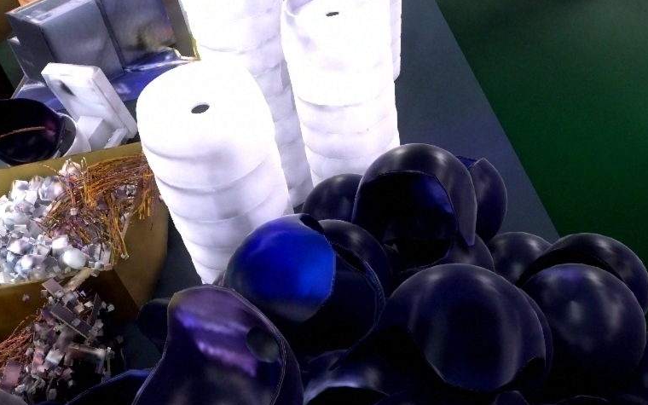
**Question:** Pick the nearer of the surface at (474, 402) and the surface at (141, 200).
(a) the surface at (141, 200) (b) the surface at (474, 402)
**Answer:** b

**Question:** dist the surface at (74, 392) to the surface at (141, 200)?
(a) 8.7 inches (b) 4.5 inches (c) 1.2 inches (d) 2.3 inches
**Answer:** a

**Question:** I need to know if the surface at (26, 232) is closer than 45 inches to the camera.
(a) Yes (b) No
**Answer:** a

